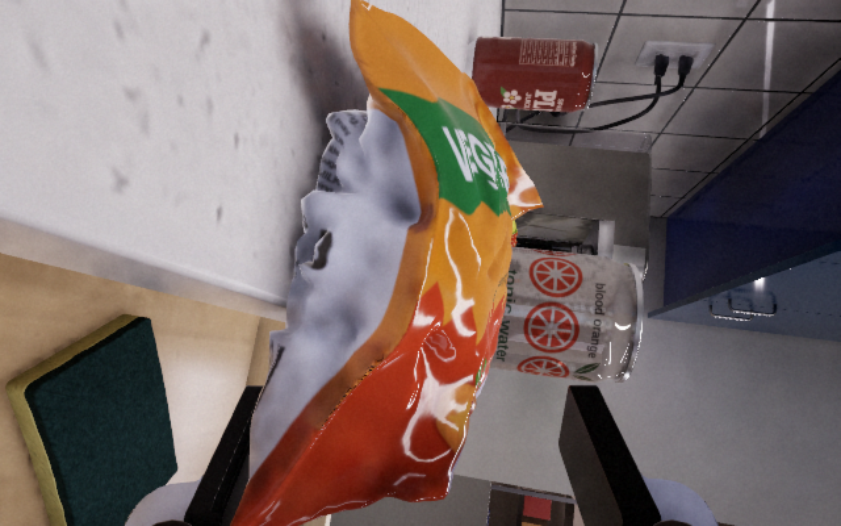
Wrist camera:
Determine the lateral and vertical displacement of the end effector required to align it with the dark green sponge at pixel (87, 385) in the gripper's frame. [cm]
15.6 centimetres to the left, 6.1 centimetres down
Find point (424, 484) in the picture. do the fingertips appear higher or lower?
Higher
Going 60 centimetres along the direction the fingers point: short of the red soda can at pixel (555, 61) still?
No
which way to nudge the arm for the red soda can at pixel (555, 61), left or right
Right
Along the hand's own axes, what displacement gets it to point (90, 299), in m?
0.165 metres to the left, 0.033 metres down, 0.105 metres forward
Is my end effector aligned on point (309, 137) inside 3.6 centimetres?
No
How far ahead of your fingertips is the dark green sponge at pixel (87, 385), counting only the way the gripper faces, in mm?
73 millimetres
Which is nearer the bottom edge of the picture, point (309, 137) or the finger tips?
The finger tips
